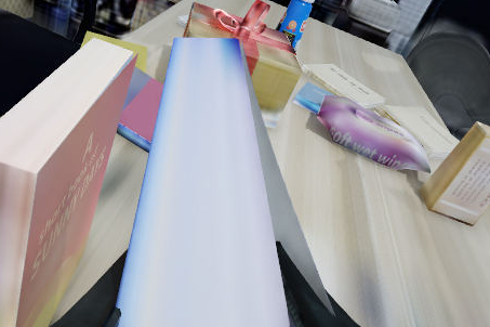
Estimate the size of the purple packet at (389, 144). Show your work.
True span ≈ 22.4 cm
Endpoints: (319, 109), (429, 164)
Apparent span = √((429 - 319)² + (164 - 109)²) = 123 px
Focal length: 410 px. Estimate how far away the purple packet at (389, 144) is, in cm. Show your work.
Depth = focal length · true span / apparent span = 410 · 22.4 / 123 = 74.7 cm
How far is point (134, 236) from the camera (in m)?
0.080
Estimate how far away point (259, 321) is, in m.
0.065
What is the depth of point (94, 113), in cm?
23.0
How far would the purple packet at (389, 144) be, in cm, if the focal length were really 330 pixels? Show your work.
Depth = focal length · true span / apparent span = 330 · 22.4 / 123 = 60.1 cm
